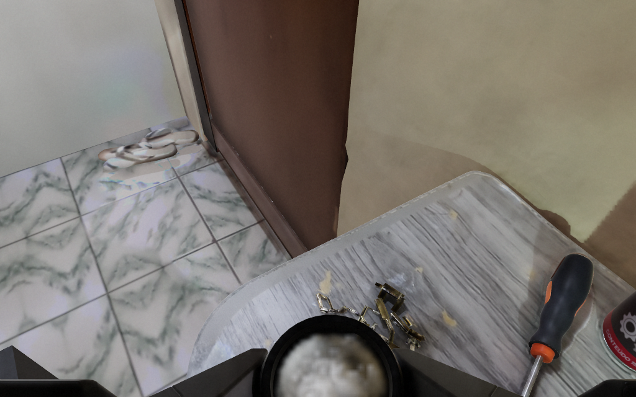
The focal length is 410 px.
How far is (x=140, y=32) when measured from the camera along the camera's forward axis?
1.563m

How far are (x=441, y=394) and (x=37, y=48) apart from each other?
1.755 metres

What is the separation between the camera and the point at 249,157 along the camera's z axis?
1315 mm

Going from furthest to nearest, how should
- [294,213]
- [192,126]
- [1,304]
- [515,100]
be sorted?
[192,126]
[1,304]
[294,213]
[515,100]

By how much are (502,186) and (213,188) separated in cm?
134.0

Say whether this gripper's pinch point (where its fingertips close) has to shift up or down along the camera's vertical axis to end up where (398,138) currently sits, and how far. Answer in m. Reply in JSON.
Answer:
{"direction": "up", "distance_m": 0.123}

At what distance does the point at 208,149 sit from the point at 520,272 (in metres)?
1.575

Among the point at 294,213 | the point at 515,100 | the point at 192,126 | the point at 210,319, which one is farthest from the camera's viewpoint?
the point at 192,126

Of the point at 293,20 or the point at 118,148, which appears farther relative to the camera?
the point at 118,148

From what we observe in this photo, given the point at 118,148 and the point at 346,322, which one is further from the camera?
the point at 118,148

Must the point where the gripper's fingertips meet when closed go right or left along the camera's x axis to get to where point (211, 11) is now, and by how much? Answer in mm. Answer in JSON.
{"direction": "left", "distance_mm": 275}

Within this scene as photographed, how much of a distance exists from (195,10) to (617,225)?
1.174 metres

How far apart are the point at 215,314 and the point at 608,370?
11.16 inches

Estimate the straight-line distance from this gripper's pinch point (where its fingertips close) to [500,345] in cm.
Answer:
24.2

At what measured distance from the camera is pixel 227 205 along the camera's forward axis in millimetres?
1554

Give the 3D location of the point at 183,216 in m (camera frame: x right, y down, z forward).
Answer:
(-0.492, 0.067, 1.514)

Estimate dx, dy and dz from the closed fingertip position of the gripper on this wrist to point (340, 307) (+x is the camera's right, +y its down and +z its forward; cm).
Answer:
(1.6, 4.0, 21.2)

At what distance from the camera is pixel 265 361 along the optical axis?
0.089 m

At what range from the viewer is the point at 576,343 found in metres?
0.302

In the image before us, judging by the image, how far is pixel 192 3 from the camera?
1.186 metres

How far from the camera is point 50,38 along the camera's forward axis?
4.660ft

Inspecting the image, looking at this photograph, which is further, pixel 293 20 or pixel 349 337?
pixel 293 20

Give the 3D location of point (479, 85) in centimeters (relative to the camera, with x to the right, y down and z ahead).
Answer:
(15.6, -10.9, 39.8)

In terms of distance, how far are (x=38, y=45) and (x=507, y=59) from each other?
5.213 feet

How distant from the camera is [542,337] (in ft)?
0.933

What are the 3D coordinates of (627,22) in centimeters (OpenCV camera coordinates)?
(20.5, -11.7, 27.3)

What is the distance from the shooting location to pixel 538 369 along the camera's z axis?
278 millimetres
